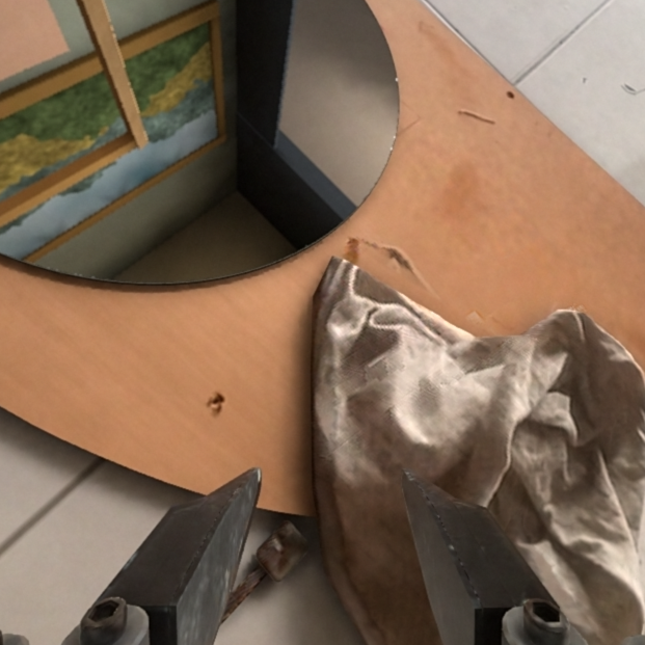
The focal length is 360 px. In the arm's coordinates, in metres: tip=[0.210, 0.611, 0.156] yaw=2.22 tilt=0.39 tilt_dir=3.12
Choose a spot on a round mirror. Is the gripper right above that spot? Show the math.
Round mirror: at (36, 38)
Spot straight below the gripper: (294, 450)
Error right in the image ≈ -0.157 m
Error up in the image ≈ 0.227 m
Image right, in the arm's axes = (cos(yaw), sin(yaw)) = (cos(2.22), sin(2.22)) = (-0.605, 0.797)
Image up, in the arm's axes = (-sin(yaw), cos(yaw)) = (-0.797, -0.605)
Move = error right × image right + error up × image up = -0.157 × (-0.605, 0.797) + 0.227 × (-0.797, -0.605) = (-0.086, -0.262) m
Target = tip + move = (0.210, 0.611) + (-0.086, -0.262) = (0.124, 0.349) m
Distance to move = √((-0.086)² + (-0.262)²) = 0.276 m
Lined up (within 0.02 m)? 0.276 ≥ 0.02, so no
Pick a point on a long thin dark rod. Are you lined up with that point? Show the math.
Long thin dark rod: at (283, 561)
Spot straight below the gripper: (294, 450)
Error right in the image ≈ -0.004 m
Error up in the image ≈ -0.050 m
Image right, in the arm's axes = (cos(yaw), sin(yaw)) = (cos(2.22), sin(2.22)) = (-0.605, 0.797)
Image up, in the arm's axes = (-sin(yaw), cos(yaw)) = (-0.797, -0.605)
Move = error right × image right + error up × image up = -0.004 × (-0.605, 0.797) + (-0.050) × (-0.797, -0.605) = (0.042, 0.027) m
Target = tip + move = (0.210, 0.611) + (0.042, 0.027) = (0.252, 0.638) m
Distance to move = √(0.042² + 0.027²) = 0.050 m
Lined up (within 0.02 m)? 0.050 ≥ 0.02, so no
